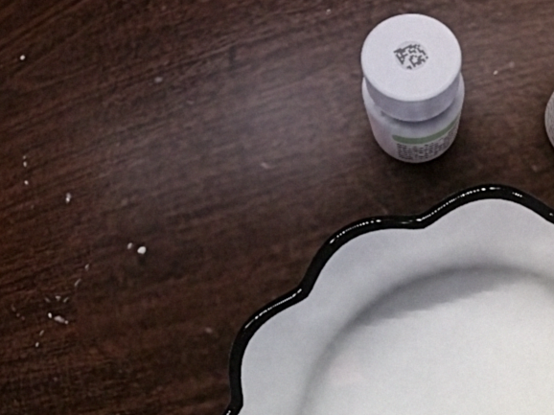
Input: how about the spot at column 302, row 396, is it farther than 8.4 centimetres from the camera
Output: yes
Input: Let me know the depth of the spot at column 121, row 250. Use a full sentence.
Output: The spot at column 121, row 250 lies at roughly 18.7 centimetres from the camera.
Input: Estimate the distance between the camera and the spot at column 427, row 334. Use a full sentence.
Output: The range from the camera to the spot at column 427, row 334 is 14.4 centimetres.
Input: Distance of the spot at column 302, row 200 from the lens? Use a full sentence.
Output: In camera coordinates, the spot at column 302, row 200 has a depth of 17.1 centimetres.
